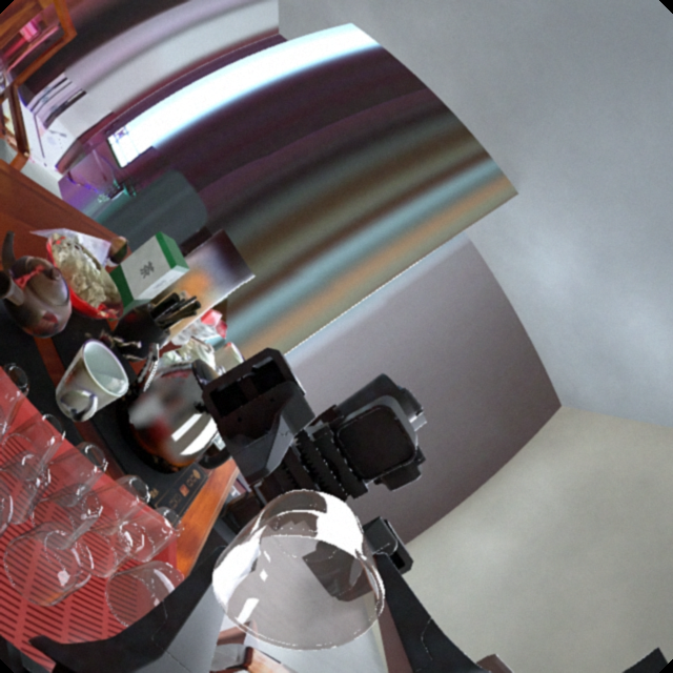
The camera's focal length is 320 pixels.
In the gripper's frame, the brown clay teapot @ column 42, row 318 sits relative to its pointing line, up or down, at 5.6cm up.
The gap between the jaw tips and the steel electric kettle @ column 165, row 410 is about 35.1cm.
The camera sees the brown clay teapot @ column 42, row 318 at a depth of 27.0cm.
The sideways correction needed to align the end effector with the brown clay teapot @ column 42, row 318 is 33.7cm left.
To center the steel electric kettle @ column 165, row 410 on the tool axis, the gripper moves 21.2cm left and 8.8cm down.
